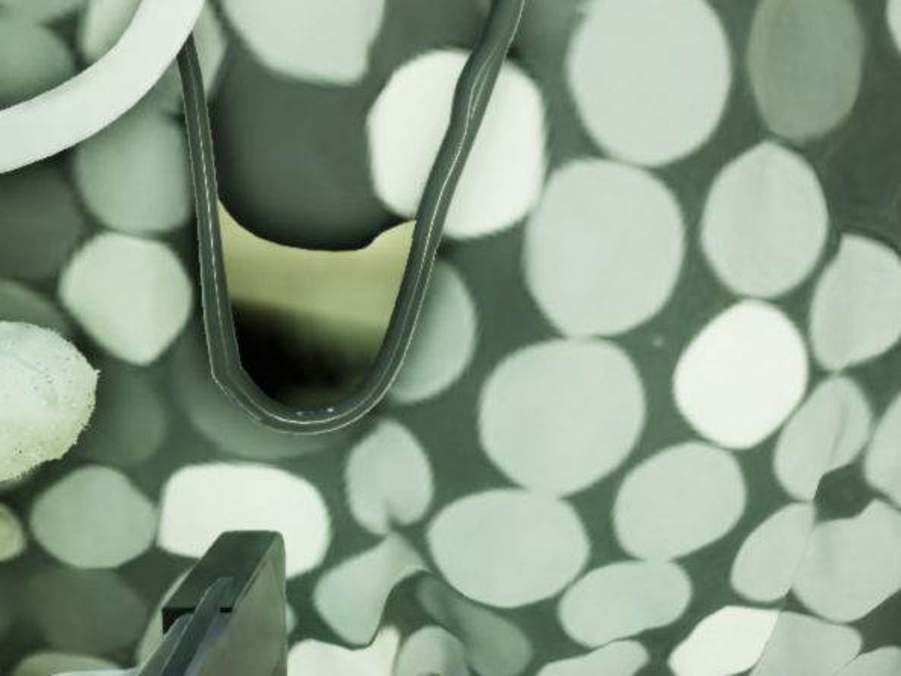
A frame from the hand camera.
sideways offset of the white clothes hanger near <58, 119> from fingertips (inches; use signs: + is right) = -4.1
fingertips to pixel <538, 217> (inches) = 4.7
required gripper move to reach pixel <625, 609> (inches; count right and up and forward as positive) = (1.0, -3.5, 6.0)
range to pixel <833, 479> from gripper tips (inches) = 8.0
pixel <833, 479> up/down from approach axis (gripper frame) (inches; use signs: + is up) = -2.1
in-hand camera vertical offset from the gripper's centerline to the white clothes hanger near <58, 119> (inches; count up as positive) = 2.3
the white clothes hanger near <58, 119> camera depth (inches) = 7.9
